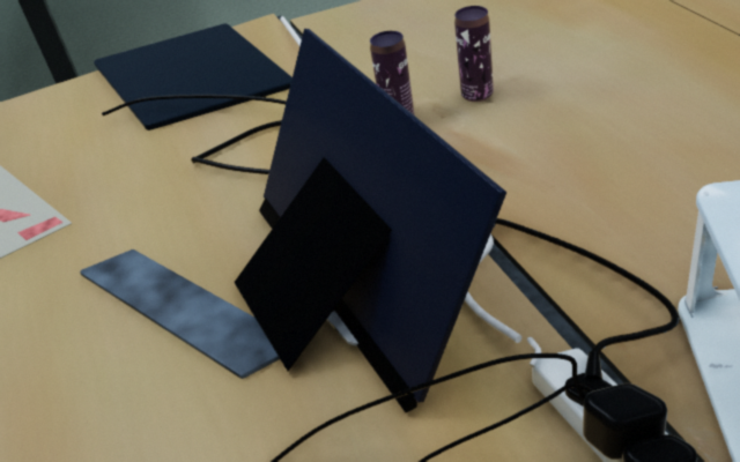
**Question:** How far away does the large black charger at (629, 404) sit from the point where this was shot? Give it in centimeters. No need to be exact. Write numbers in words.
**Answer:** sixty-five centimetres

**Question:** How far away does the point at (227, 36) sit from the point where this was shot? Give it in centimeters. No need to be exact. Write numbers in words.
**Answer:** one hundred forty-six centimetres

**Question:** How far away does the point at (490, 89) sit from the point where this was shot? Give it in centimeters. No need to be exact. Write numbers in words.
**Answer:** one hundred eighteen centimetres

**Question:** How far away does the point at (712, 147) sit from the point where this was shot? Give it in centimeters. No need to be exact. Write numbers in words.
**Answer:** one hundred three centimetres

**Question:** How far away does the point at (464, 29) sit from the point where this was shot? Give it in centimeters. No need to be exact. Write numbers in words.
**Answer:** one hundred twelve centimetres

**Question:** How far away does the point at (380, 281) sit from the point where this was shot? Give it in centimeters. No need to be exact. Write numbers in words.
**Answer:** eighty-two centimetres

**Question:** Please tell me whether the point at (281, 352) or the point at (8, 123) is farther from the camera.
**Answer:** the point at (8, 123)

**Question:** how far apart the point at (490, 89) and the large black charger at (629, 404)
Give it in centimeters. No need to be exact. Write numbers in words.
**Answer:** sixty-four centimetres

